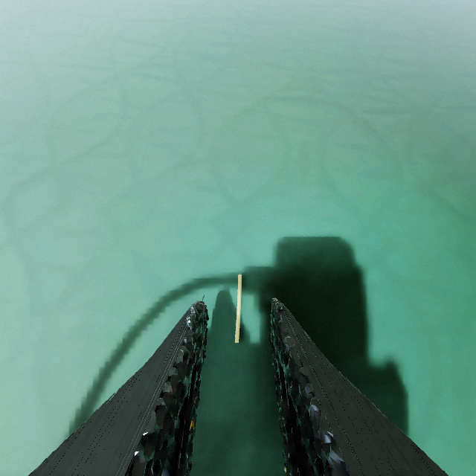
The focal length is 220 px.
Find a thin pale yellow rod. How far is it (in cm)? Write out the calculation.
Pixel: (240, 277)
Edge pixels: (236, 342), (240, 274)
Size in pixels = sqrt((240 - 236)**2 + (342 - 274)**2) = 68 px
Actual size ~ 3.4 cm
Depth = focal length * actual size / size in pixels = 220 * 3.4 / 68 = 11.0 cm
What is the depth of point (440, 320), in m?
0.114
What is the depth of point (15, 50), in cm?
19.7
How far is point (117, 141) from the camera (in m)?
0.158
